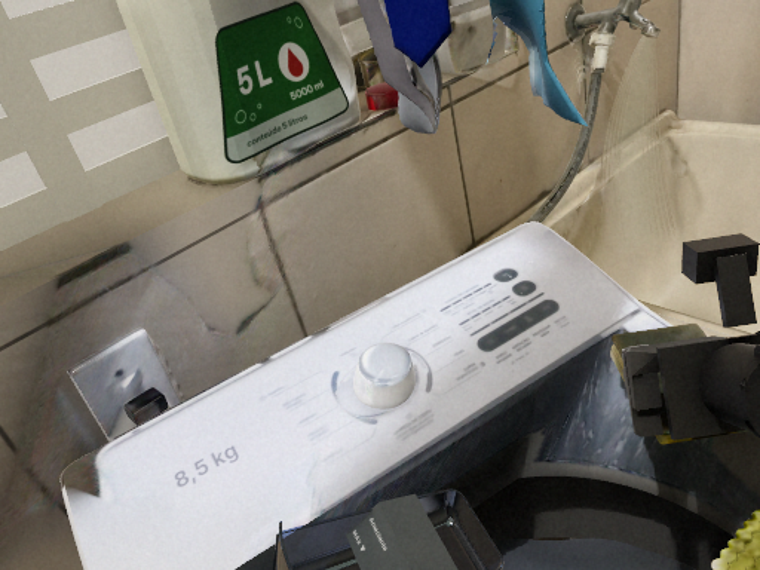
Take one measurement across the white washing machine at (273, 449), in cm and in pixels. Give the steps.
Physical size ~ 55.6 cm
Endpoints: (78, 554), (606, 273)
Size in pixels = sqrt((606 - 78)**2 + (554 - 273)**2) = 598 px
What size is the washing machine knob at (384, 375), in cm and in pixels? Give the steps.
Physical size ~ 6.2 cm
Endpoints: (384, 343), (384, 409)
Size in pixels = 409 - 343 = 66 px
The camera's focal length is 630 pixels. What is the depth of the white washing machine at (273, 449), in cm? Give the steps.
Depth = focal length * physical size / size in pixels = 630 * 55.6 / 598 = 58.6 cm
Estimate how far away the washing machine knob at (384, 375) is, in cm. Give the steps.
Depth = focal length * physical size / size in pixels = 630 * 6.2 / 66 = 59.2 cm
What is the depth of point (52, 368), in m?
0.57
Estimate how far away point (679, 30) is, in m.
1.18
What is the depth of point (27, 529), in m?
0.59
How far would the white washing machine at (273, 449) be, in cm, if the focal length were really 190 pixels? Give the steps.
Depth = focal length * physical size / size in pixels = 190 * 55.6 / 598 = 17.7 cm
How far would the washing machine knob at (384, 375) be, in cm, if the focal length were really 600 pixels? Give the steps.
Depth = focal length * physical size / size in pixels = 600 * 6.2 / 66 = 56.4 cm
